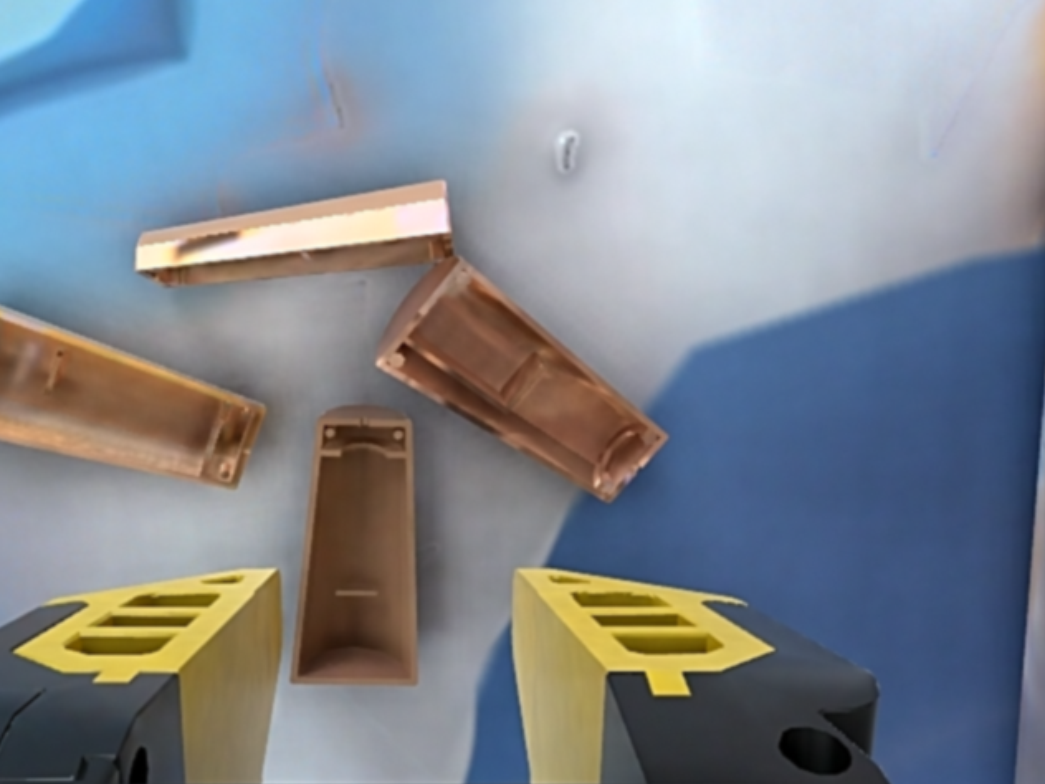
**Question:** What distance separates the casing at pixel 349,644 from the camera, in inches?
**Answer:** Estimated at 7.4 in.

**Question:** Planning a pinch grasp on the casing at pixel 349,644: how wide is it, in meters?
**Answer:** Around 0.018 m across.

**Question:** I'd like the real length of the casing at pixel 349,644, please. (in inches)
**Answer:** 1.9 in or so.

